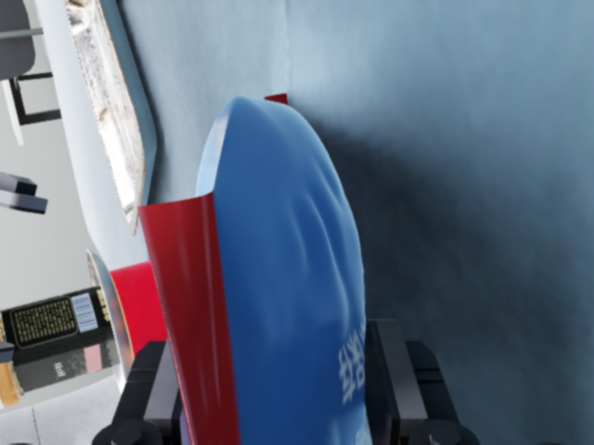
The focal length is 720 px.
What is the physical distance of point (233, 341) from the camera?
123mm

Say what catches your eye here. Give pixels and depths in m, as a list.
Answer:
- silver round plate (108, 289): 0.563 m
- silver tray (103, 47): 0.630 m

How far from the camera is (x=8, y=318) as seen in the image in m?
0.56

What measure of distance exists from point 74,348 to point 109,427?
0.47m

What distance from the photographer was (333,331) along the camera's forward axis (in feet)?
0.51

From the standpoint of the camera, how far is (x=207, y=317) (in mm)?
119

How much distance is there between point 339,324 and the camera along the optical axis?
0.16 metres

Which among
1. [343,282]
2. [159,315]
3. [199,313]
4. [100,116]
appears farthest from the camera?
[100,116]

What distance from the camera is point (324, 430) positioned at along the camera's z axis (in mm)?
149

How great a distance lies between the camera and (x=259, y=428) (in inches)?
4.98

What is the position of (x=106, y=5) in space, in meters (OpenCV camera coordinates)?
(-0.139, -0.159, 0.521)

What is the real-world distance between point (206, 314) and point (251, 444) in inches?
1.00

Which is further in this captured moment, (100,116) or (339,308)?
(100,116)

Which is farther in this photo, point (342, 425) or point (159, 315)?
point (159, 315)

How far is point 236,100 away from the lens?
157 mm

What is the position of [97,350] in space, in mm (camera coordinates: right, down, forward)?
(-164, 106, 588)

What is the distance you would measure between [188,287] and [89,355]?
0.51m

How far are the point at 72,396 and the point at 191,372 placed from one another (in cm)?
87.8
